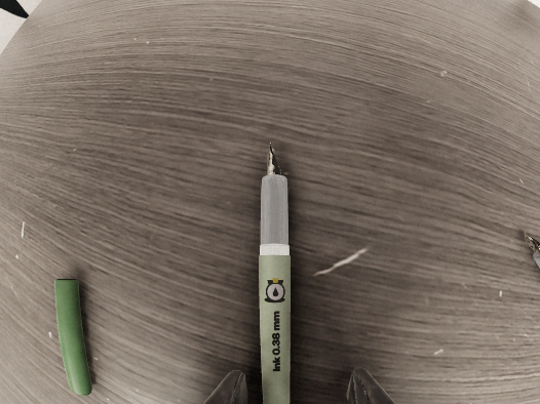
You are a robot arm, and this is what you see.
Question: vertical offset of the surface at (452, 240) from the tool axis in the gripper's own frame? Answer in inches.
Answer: The gripper's vertical error to the surface at (452, 240), expressed in its own frame, is 1.7 inches up.

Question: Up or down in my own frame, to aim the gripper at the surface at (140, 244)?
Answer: To aim directly at the surface at (140, 244), the end effector must shift, in its own frame, up.

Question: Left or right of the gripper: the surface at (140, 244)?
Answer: Left, judging by the image.

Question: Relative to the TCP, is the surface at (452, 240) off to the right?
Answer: Yes.

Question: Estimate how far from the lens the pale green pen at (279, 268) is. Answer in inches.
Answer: The pale green pen at (279, 268) sits about 3.8 inches away.

